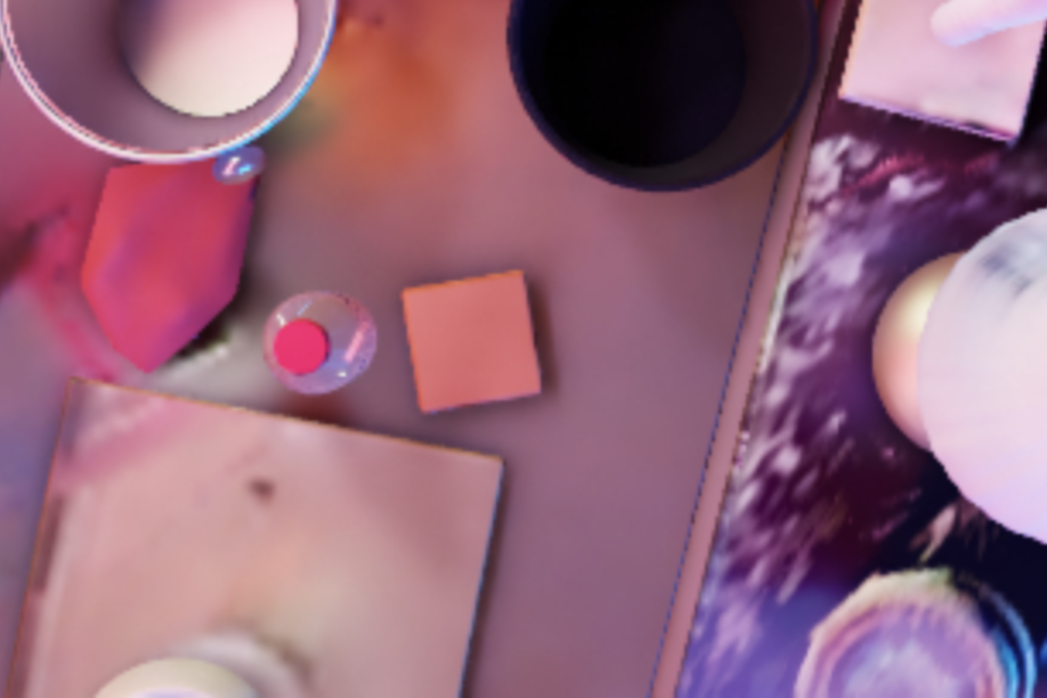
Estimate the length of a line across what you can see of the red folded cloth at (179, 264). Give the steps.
Physical size ≈ 9.8 cm
Edges: (89, 242), (238, 279)
Size in pixels = sqrt((238 - 89)^2 + (279 - 242)^2) = 154 px
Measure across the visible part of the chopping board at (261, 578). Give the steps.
Physical size ≈ 28.3 cm
Edges: (38, 535), (475, 619)
Size in pixels = sqrt((475 - 38)^2 + (619 - 535)^2) = 445 px
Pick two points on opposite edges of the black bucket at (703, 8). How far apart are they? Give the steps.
Physical size ≈ 17.8 cm
Edges: (506, 35), (817, 35)
Size in pixels = 817 - 506 = 311 px
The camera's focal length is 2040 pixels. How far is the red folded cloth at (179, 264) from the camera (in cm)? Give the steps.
Distance from the camera = focal length * physical size / size in pixels = 2040 * 9.8 / 154 = 129.8 cm
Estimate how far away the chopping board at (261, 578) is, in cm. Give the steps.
Distance from the camera = focal length * physical size / size in pixels = 2040 * 28.3 / 445 = 129.7 cm
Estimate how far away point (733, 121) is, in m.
1.314
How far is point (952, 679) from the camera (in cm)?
107.4
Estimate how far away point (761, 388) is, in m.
1.078
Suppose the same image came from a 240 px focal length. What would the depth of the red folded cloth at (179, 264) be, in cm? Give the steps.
Distance from the camera = focal length * physical size / size in pixels = 240 * 9.8 / 154 = 15.3 cm
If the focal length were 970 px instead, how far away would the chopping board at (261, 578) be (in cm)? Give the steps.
Distance from the camera = focal length * physical size / size in pixels = 970 * 28.3 / 445 = 61.7 cm
